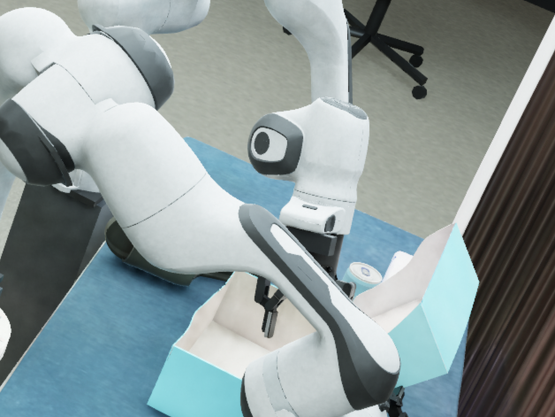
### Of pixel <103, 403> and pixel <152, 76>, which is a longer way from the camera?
Pixel <103, 403>.

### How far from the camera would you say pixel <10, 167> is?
1.56 m.

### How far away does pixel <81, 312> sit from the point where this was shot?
2.10 m.

